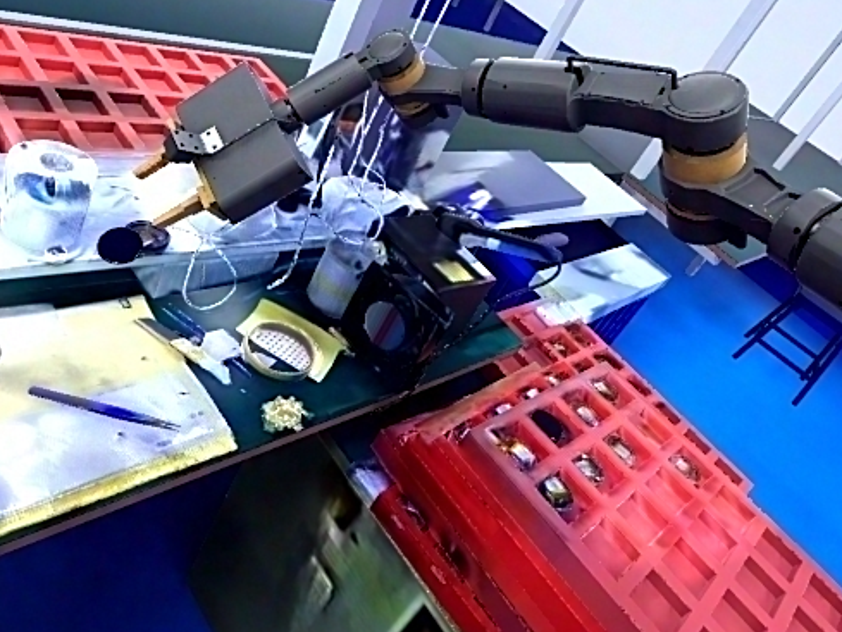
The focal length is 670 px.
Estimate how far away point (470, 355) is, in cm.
97.5
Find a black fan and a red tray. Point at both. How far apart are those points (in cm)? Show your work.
Black fan: at (395, 338), depth ≈ 83.2 cm
Red tray: at (457, 607), depth ≈ 77.0 cm
Gap across the image ≈ 30.9 cm
Depth gap = 83.2 − 77.0 = 6.2 cm
Straight-line distance = √(gap across the image² + depth gap²) = √(30.9² + 6.2²) = 31.5 cm
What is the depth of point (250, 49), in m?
1.487
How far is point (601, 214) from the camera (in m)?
1.455
